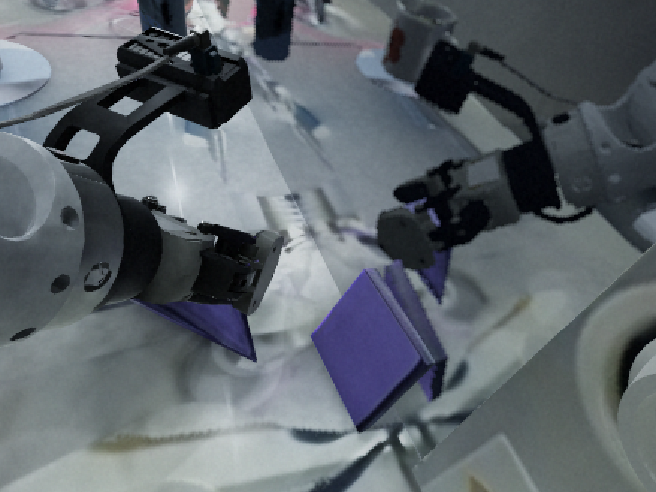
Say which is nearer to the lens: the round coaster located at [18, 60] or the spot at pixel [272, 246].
the spot at pixel [272, 246]

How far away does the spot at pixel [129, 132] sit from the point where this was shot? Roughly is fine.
21 centimetres

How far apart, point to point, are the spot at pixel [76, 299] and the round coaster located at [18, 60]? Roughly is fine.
45 centimetres

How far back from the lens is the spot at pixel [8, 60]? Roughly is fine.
48 centimetres

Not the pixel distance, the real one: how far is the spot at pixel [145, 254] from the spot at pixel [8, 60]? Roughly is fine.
42 centimetres

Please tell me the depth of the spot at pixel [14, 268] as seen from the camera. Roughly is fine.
13 centimetres

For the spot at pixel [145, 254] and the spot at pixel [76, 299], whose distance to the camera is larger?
the spot at pixel [145, 254]

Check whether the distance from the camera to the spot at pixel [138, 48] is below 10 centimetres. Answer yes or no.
no

